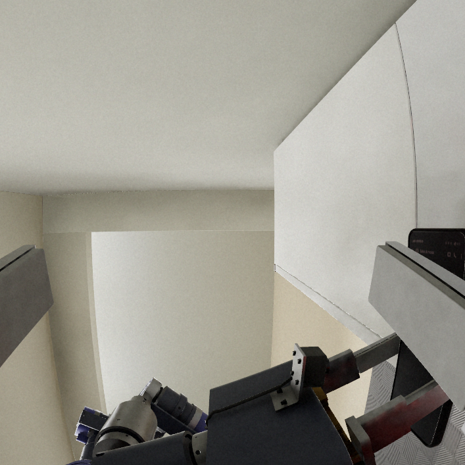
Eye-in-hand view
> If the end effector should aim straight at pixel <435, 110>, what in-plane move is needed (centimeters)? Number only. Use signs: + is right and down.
+22.2, -8.6
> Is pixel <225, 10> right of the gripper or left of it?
right
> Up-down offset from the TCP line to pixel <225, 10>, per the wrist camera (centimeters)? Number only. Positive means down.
-21.0
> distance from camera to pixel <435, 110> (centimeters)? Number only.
25.3
